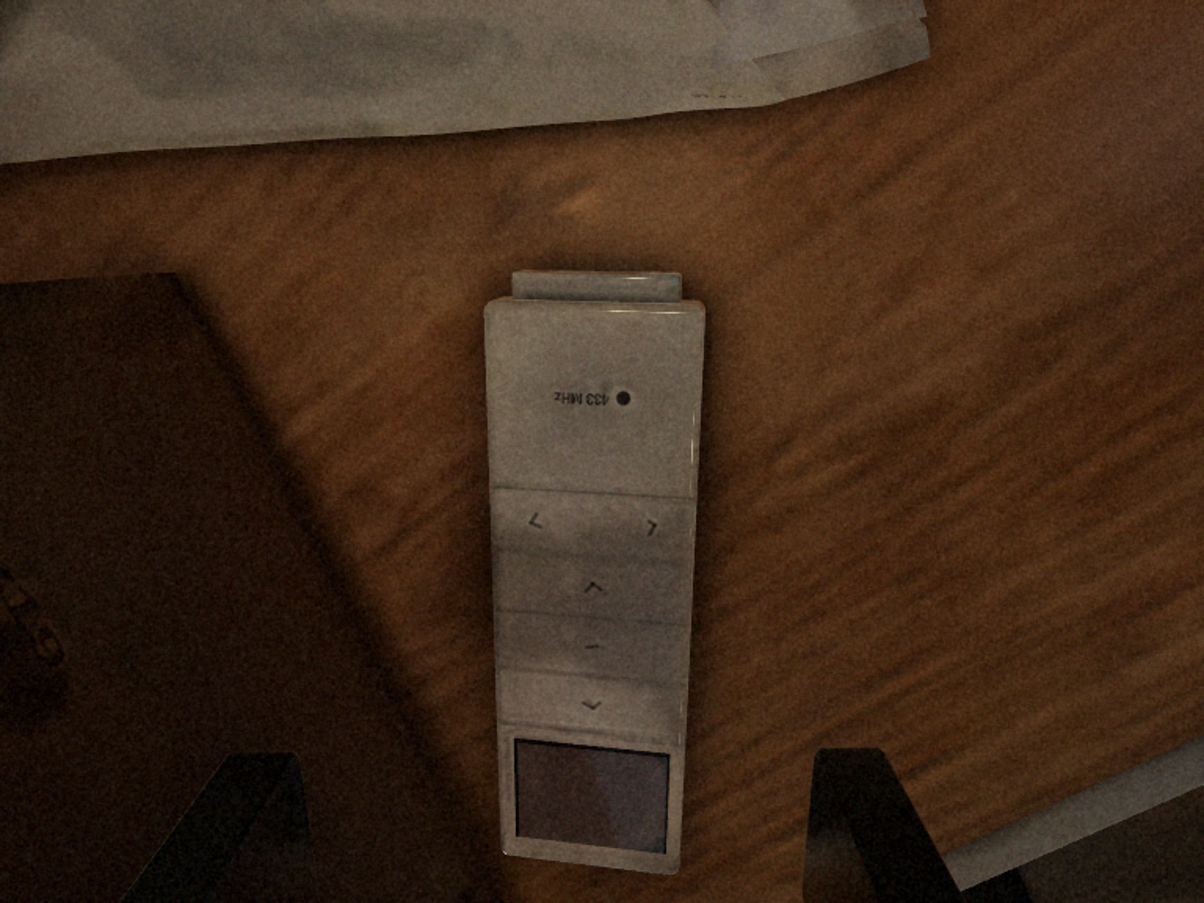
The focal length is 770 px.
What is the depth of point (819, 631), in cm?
17.2
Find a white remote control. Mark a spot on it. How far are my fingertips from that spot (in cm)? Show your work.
Where the fingertips would meet: pixel (560, 799), depth: about 9.2 cm
White remote control: pixel (615, 792), depth: about 17.3 cm
Forward = object depth - fingertip depth = 17.3 - 9.2 = 8.1 cm
Right of the fingertips: about 0.8 cm
Down from the fingertips: about 3.5 cm
Distance = sqrt(forward^2 + right^2 + down^2) = sqrt(8.1^2 + 0.8^2 + 3.5^2) = 8.9 cm
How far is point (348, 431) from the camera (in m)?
0.18
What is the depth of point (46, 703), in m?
0.11
